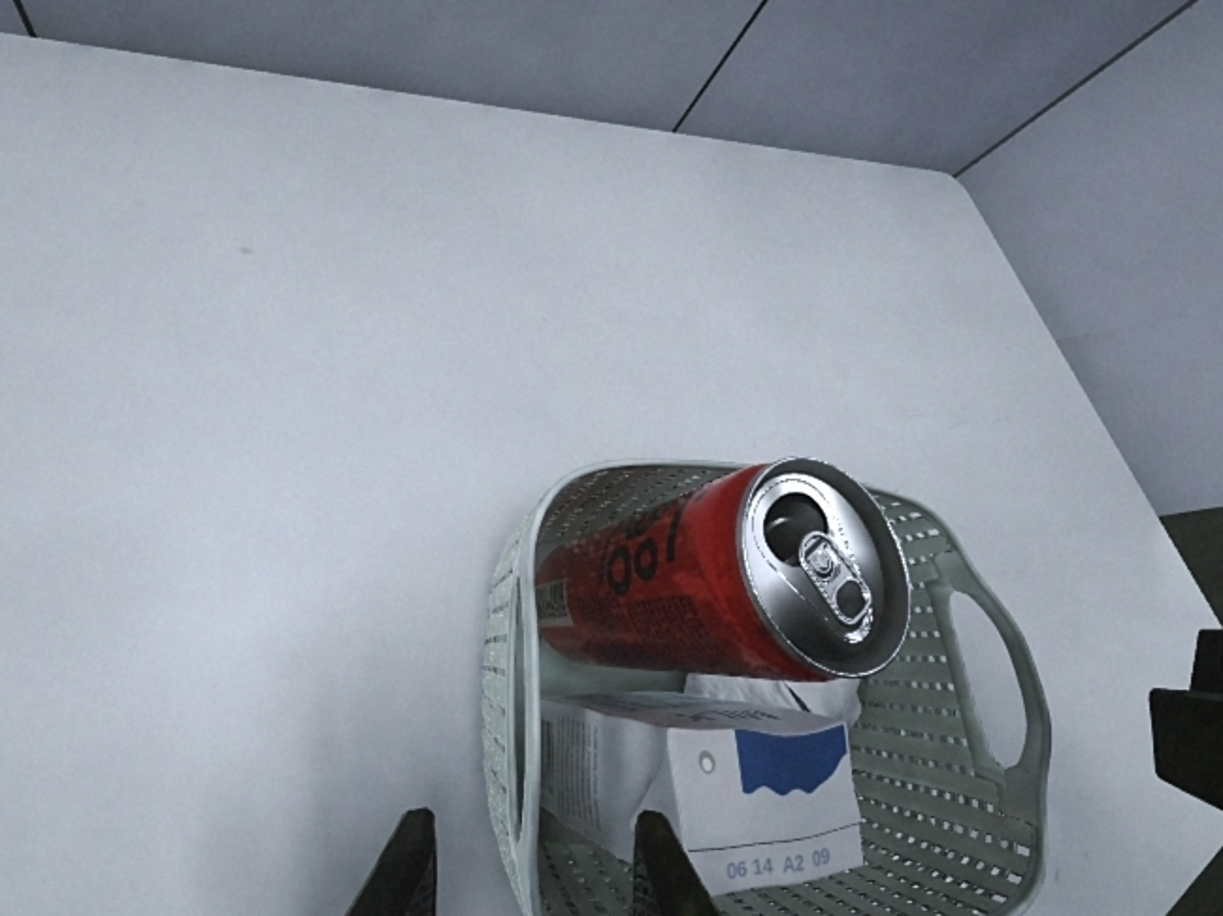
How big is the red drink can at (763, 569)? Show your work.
True size: about 13.6 cm
Opposite edges: (537, 569), (907, 569)
Apparent size = 907 - 537 = 370 px
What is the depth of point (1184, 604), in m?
0.45
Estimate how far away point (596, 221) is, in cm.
36.2
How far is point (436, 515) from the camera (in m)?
0.25
